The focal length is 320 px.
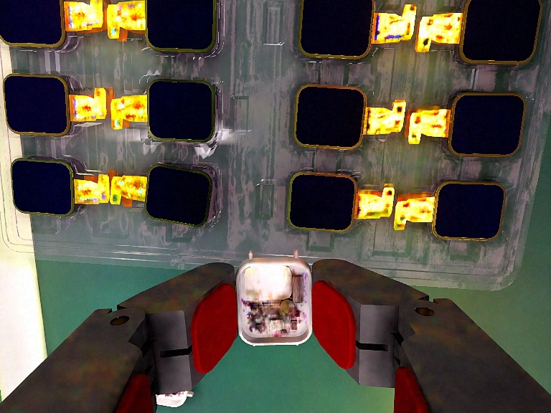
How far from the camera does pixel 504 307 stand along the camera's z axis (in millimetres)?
215

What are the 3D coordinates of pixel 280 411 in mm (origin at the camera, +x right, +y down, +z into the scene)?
(3, 150, 236)

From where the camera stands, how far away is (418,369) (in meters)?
0.083

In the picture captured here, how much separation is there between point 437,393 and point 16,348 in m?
0.283

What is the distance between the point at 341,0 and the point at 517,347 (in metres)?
0.247

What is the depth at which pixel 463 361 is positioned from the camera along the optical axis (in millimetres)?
84

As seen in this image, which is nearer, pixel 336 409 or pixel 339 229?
pixel 339 229

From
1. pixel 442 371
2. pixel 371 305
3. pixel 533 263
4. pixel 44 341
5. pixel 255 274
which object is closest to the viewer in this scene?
pixel 442 371

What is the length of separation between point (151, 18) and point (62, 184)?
11.2 cm

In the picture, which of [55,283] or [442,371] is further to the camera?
[55,283]

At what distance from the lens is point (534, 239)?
20.6 centimetres

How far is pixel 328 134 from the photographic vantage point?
0.611ft

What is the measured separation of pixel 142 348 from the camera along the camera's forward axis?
0.372 ft

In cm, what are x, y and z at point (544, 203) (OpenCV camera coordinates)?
(16.8, -0.2, 20.2)

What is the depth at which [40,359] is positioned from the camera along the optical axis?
0.236 m

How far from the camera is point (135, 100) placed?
0.190m

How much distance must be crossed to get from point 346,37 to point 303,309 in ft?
0.481
